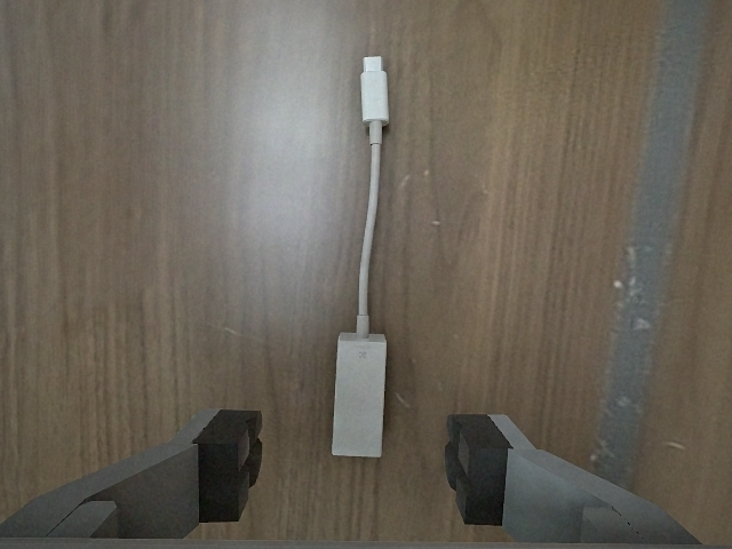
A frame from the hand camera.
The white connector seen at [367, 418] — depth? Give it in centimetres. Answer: 13.8 centimeters
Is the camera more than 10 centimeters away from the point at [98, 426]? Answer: yep
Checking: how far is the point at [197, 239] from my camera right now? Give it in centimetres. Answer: 14.5 centimeters
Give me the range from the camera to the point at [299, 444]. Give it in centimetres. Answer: 15.5 centimeters
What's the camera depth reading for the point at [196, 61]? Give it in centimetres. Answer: 13.8 centimeters
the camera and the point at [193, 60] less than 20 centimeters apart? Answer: yep
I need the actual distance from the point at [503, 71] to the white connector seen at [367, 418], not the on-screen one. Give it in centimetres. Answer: 15.7 centimeters
